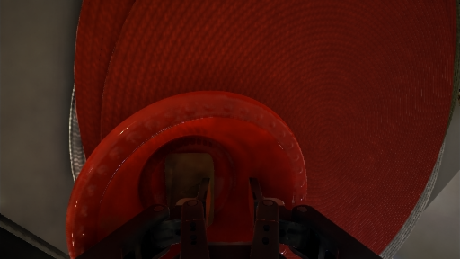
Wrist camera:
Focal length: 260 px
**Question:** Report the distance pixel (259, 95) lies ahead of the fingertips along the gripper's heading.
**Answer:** 2.6 centimeters.

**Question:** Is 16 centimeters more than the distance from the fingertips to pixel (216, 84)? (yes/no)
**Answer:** Yes.

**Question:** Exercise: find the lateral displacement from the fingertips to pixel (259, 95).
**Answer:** Right: 2.3 centimeters.

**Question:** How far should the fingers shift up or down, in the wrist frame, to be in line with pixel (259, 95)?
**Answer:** Up: 6.5 centimeters.

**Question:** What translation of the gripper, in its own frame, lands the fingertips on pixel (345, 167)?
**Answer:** Right: 11.8 centimeters, down: 1.3 centimeters and forward: 6.6 centimeters.

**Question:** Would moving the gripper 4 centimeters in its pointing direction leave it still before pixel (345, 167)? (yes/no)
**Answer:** Yes.

